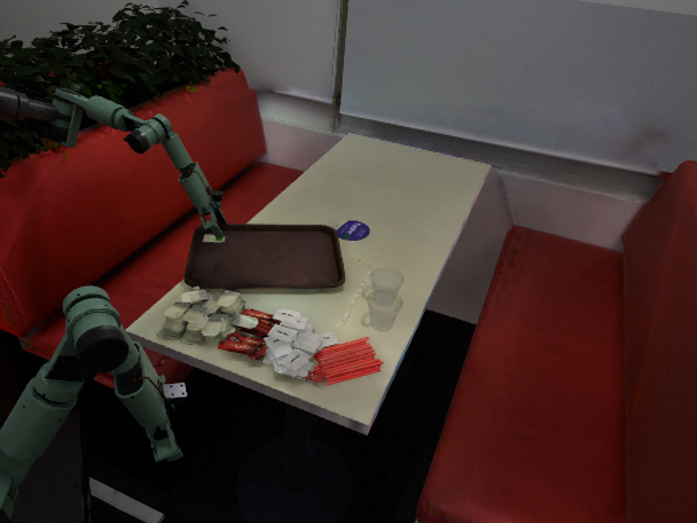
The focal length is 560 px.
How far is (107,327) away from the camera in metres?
0.640

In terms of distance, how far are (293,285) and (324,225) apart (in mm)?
315

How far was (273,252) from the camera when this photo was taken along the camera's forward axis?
157.2 cm

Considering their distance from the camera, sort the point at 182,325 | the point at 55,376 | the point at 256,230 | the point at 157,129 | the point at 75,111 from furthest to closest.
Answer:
the point at 256,230
the point at 75,111
the point at 157,129
the point at 182,325
the point at 55,376

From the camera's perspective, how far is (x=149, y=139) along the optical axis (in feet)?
4.396

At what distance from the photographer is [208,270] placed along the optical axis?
147.4cm

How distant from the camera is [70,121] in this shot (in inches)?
57.60

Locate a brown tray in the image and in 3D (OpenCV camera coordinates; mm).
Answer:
(285,252), at (-180, -27, 1577)

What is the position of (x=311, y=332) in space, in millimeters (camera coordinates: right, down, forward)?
(-89, 165, 1303)

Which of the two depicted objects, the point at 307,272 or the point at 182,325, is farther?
the point at 307,272

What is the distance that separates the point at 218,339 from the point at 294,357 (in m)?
0.198

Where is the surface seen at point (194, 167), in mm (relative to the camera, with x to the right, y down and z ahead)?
(-412, -250, 1473)

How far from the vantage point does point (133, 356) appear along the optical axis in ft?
2.505

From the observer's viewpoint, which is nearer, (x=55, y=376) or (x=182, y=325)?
(x=55, y=376)

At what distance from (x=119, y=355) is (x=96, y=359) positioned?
2.5 cm

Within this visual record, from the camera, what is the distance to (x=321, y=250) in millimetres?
1598

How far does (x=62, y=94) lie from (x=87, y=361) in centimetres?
108.2

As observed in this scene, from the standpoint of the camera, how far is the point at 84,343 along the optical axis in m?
0.621
